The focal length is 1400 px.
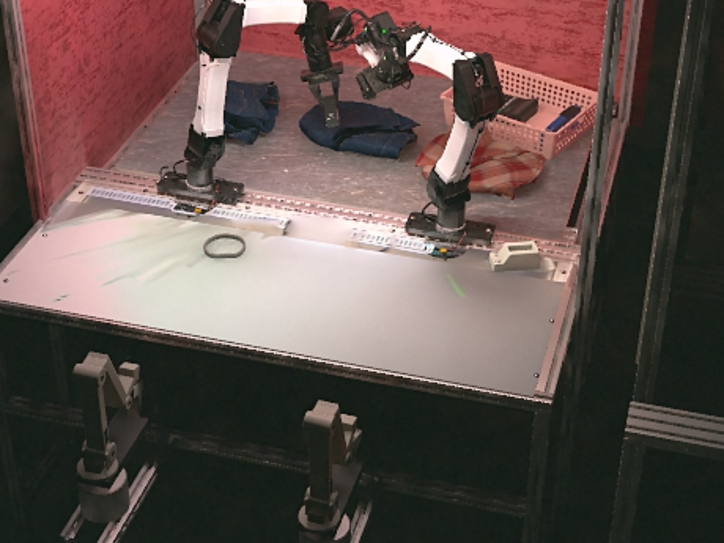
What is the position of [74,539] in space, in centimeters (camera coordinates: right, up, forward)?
(-57.4, -53.5, 281.1)

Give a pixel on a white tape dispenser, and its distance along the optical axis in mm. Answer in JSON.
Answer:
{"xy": [517, 252], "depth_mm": 3051}

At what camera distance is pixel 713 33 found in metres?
3.59

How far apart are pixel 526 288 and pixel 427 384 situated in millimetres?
373

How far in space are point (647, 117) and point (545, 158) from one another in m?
1.71

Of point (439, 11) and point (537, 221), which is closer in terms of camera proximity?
point (537, 221)

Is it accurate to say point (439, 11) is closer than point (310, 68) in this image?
No

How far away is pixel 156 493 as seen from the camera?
3.58 metres

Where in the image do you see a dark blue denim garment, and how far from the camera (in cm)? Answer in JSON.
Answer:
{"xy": [375, 140], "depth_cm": 344.6}

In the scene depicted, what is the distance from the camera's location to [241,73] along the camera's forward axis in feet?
12.64

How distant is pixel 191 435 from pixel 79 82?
89.2 cm

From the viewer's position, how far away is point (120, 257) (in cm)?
310.3

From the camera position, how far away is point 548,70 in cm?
376.3

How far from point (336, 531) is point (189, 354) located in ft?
4.74

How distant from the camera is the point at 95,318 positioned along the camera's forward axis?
2.92 metres

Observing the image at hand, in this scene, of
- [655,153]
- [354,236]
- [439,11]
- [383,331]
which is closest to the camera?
[383,331]

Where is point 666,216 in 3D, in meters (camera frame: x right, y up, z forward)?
(0.580, 0.105, 2.664)

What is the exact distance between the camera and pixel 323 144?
348.8 cm

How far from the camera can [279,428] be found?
3.79 meters
